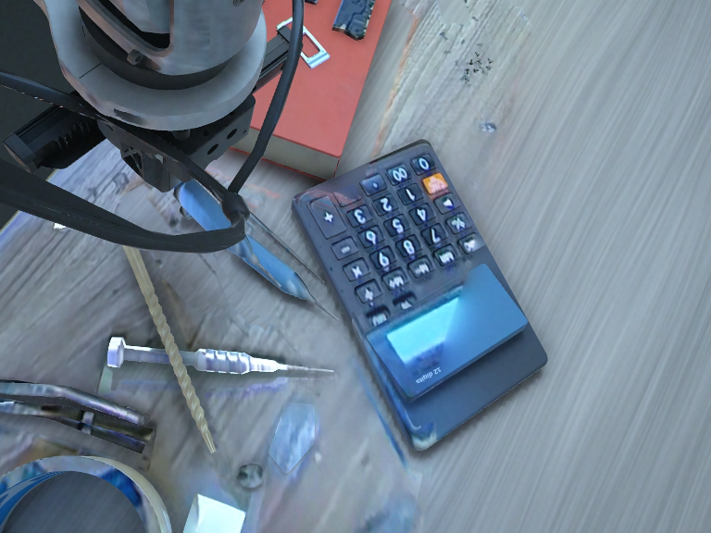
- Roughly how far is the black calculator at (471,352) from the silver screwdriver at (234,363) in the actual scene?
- around 135 millimeters
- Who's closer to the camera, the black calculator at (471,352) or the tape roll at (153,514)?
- the tape roll
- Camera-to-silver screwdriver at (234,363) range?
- around 354 millimeters
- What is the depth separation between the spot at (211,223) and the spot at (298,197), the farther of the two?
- around 73 millimeters
